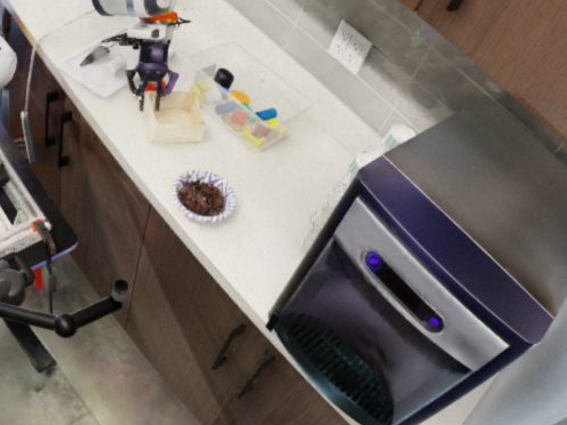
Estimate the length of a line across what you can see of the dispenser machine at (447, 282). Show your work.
True size ≈ 36.2 cm
Endpoints: (346, 190), (524, 353)
Size in pixels = √((524 − 346)² + (353 − 190)²) = 241 px
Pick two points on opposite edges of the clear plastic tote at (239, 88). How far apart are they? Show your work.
True size ≈ 34.1 cm
Endpoints: (197, 52), (290, 132)
Size in pixels = √((290 − 197)² + (132 − 52)²) = 123 px
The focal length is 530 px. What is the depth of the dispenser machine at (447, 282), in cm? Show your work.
Distance from the camera = focal length × true size ÷ size in pixels = 530 × 36.2 ÷ 241 = 79.6 cm
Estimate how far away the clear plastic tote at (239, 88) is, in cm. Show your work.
Distance from the camera = focal length × true size ÷ size in pixels = 530 × 34.1 ÷ 123 = 146.9 cm
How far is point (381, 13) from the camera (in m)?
1.34
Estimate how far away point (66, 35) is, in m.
1.42
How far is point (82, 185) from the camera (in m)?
1.47
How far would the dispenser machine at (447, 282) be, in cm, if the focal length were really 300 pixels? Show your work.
Distance from the camera = focal length × true size ÷ size in pixels = 300 × 36.2 ÷ 241 = 45.1 cm
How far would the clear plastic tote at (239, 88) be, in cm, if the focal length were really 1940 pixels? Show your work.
Distance from the camera = focal length × true size ÷ size in pixels = 1940 × 34.1 ÷ 123 = 537.8 cm
